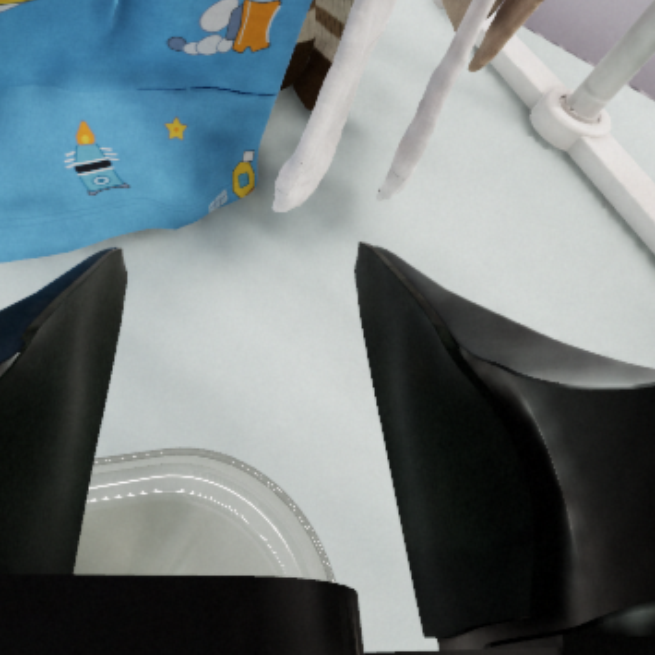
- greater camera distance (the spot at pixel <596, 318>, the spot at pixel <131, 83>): the spot at pixel <596, 318>
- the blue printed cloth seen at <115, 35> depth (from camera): 25.7 centimetres
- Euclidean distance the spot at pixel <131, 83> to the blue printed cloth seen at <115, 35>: 2.8 centimetres
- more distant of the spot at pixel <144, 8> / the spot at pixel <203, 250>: the spot at pixel <203, 250>
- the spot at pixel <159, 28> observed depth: 25.2 centimetres
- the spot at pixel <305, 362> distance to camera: 32.6 centimetres
